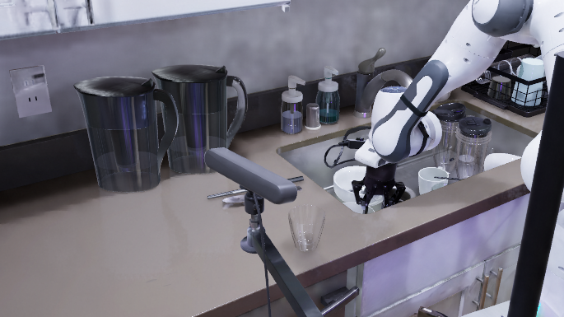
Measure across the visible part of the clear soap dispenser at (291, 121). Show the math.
True size ≈ 9.2 cm
Edges: (291, 102), (291, 134)
Size in pixels = 134 − 102 = 32 px
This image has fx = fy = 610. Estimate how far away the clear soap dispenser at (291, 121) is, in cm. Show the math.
Depth = focal length × true size ÷ size in pixels = 610 × 9.2 ÷ 32 = 175.4 cm
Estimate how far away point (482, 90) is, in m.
2.082
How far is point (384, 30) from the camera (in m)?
1.925
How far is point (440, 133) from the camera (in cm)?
138.8
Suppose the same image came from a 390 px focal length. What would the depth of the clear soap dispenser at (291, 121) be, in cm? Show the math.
Depth = focal length × true size ÷ size in pixels = 390 × 9.2 ÷ 32 = 112.1 cm
